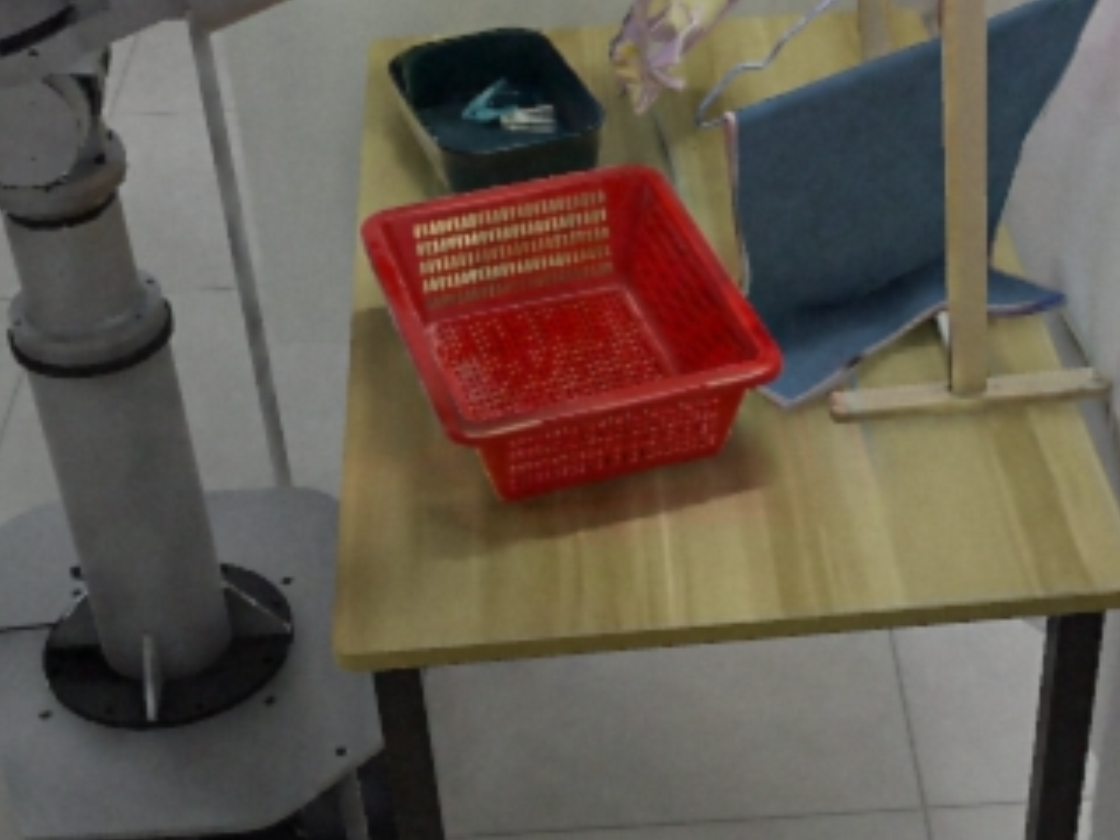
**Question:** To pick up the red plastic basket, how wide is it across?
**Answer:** about 0.27 metres

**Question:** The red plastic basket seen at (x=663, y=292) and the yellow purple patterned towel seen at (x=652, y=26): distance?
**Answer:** about 0.23 metres

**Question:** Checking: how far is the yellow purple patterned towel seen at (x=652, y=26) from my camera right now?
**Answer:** about 1.81 metres

